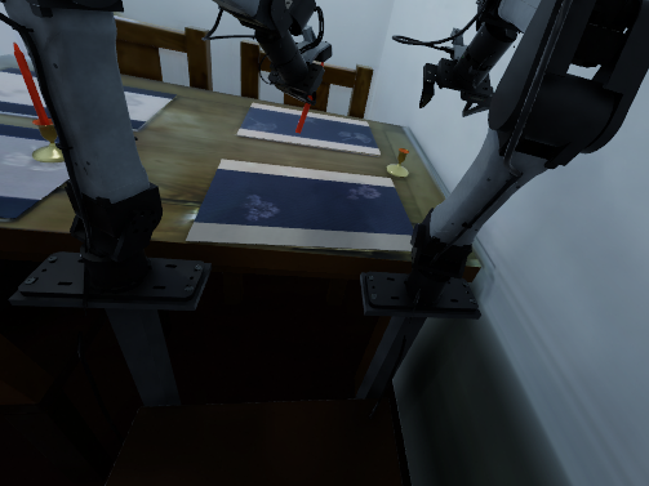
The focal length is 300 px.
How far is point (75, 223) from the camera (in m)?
0.375
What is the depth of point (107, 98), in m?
0.301
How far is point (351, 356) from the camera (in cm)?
119.8
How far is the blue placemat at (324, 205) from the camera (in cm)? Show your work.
Actual size ≈ 45.1 cm
Opposite edges: (204, 200), (405, 209)
Apparent size = √((405 − 204)² + (209 − 200)²) = 201 px
Depth = focal length × actual size ÷ apparent size = 300 × 45.1 ÷ 201 = 67.3 cm
